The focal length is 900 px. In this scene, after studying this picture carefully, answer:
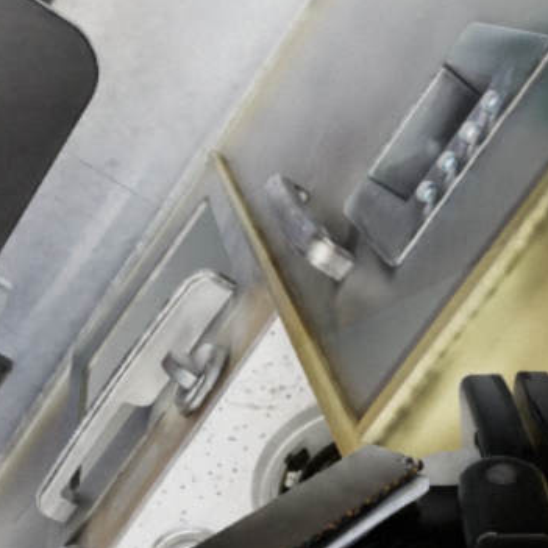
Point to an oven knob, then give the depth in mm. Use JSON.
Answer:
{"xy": [186, 370], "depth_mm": 599}

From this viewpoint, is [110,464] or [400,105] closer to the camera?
[400,105]

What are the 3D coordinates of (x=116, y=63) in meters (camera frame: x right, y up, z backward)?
(-0.176, 0.236, -1.049)

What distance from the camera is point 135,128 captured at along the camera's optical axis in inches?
42.30

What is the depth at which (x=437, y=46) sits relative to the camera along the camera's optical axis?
1.929 feet

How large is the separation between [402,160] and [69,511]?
0.393m

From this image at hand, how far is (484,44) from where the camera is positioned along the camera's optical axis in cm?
51.0

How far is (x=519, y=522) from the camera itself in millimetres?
109

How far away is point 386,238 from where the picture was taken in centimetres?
48.5

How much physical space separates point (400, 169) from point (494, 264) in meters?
0.208

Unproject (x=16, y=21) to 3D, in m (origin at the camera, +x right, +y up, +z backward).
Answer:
(-0.097, 0.095, -0.356)

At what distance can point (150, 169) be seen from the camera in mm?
1092

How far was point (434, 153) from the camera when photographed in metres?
0.566

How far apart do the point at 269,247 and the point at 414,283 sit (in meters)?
0.250

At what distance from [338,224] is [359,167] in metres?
0.046

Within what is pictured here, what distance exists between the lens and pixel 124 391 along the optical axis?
701 mm

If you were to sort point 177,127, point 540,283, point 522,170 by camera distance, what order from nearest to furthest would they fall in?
point 540,283 → point 522,170 → point 177,127

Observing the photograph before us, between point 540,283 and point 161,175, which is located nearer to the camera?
point 540,283
